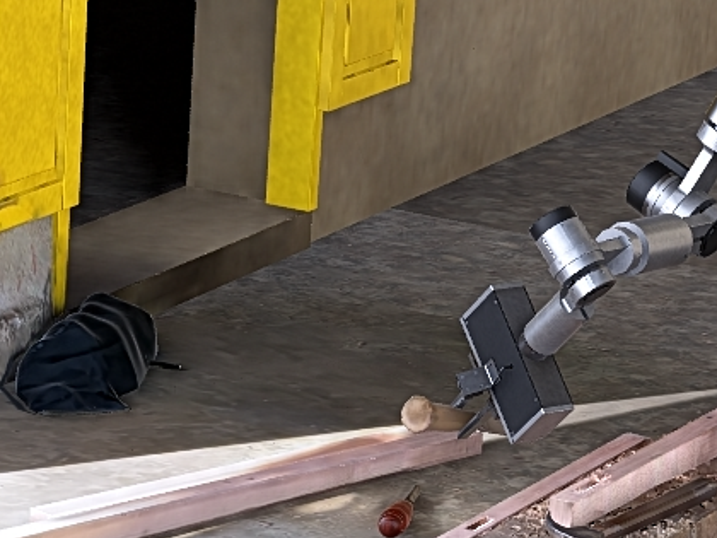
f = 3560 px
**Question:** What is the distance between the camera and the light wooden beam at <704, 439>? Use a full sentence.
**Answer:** Measured from the camera, the light wooden beam at <704, 439> is 412 centimeters away.

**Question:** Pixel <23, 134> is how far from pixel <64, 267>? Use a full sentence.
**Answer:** Between pixel <64, 267> and pixel <23, 134>, the distance is 25 centimeters.

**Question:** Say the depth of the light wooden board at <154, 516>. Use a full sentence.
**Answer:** From the lens, the light wooden board at <154, 516> is about 402 centimeters away.

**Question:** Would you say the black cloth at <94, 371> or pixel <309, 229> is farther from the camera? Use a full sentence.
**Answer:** Of the black cloth at <94, 371> and pixel <309, 229>, the one farther from the camera is pixel <309, 229>.

